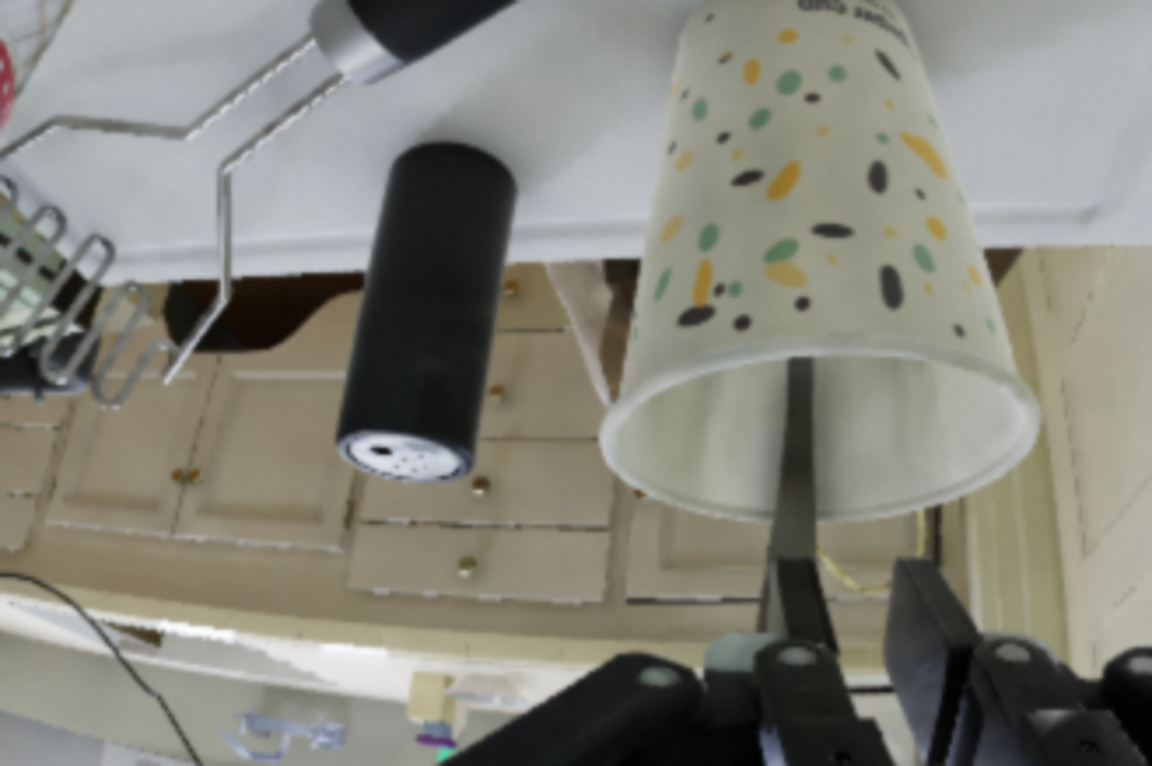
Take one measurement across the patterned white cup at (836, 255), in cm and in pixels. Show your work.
Actual span ~ 7.1 cm
Endpoints: (647, 217), (994, 287)
Span in the image = sqrt((994 - 647)**2 + (287 - 217)**2) = 354 px
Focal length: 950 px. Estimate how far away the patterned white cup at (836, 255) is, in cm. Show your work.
Distance = focal length * actual span / span in the image = 950 * 7.1 / 354 = 19.1 cm
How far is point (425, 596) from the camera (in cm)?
147.5
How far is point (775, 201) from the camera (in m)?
0.17
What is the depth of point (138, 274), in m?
0.34
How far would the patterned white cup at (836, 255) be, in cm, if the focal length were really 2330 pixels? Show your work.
Distance = focal length * actual span / span in the image = 2330 * 7.1 / 354 = 46.7 cm
